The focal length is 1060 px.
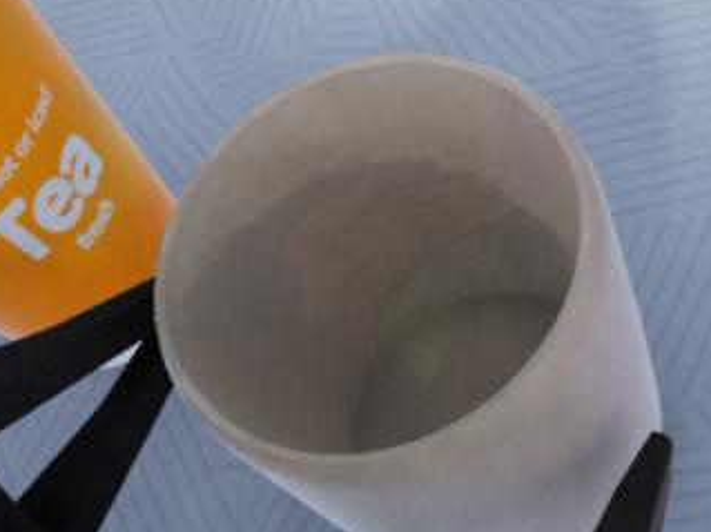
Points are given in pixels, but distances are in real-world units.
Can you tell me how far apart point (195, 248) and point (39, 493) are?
0.07 m

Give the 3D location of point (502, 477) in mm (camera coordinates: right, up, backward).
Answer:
(23, -33, -164)

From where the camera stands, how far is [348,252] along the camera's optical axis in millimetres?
231

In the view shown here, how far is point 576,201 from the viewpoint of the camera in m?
0.18

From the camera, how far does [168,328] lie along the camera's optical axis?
0.17m

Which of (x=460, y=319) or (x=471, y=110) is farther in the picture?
(x=460, y=319)

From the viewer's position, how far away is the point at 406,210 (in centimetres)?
22.7

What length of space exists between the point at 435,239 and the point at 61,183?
87mm

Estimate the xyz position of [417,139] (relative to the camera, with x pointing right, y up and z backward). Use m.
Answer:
(0.012, 0.024, -0.204)

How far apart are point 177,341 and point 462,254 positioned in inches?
3.51

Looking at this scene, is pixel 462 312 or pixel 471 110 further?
pixel 462 312

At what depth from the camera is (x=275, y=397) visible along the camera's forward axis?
8.48 inches

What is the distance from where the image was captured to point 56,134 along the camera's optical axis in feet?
0.78

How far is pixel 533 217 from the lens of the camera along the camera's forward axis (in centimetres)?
21.7

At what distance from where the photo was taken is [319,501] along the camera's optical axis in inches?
6.75

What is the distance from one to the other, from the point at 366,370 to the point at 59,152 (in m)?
0.09

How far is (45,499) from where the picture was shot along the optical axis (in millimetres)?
221

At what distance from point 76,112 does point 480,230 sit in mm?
97

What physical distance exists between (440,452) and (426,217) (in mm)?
88

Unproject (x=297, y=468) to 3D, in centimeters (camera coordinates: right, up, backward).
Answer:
(-0.9, -3.0, -15.6)

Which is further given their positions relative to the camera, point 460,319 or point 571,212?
point 460,319
